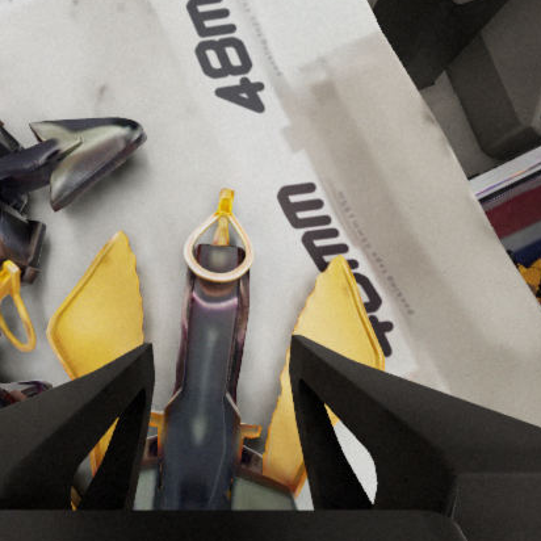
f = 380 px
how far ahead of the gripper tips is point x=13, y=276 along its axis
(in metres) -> 0.047 m
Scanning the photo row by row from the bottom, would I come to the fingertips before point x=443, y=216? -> Yes
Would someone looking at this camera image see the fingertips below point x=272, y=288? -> Yes
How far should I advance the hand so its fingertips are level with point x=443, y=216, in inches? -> 3.9 in
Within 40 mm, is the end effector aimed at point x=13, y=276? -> No
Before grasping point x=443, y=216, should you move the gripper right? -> Yes
